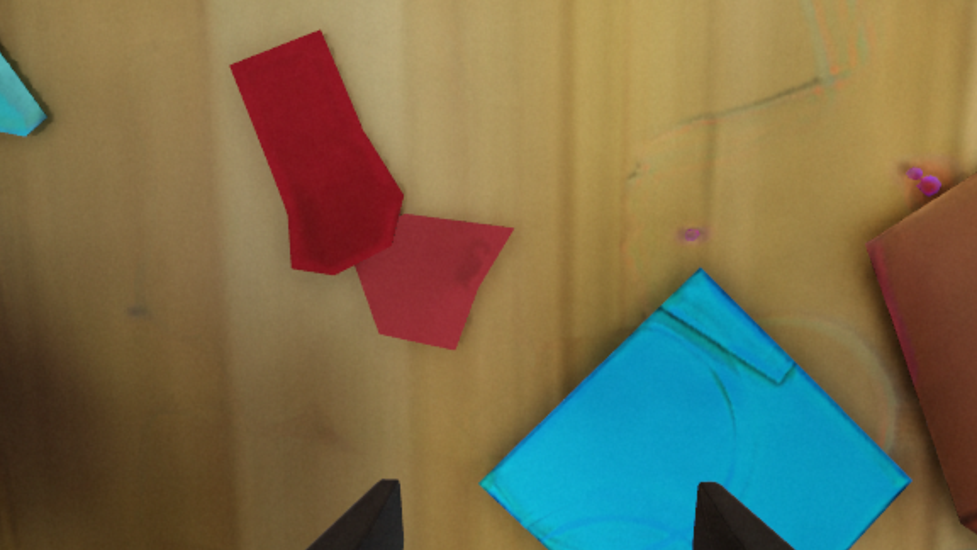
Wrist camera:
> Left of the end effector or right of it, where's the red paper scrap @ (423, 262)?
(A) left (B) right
(A)
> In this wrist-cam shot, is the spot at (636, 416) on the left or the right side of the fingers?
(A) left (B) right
(B)
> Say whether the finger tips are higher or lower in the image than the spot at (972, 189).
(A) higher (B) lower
(B)
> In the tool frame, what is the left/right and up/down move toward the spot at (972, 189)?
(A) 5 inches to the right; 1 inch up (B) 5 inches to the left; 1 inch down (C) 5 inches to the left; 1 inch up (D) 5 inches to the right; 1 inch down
(A)
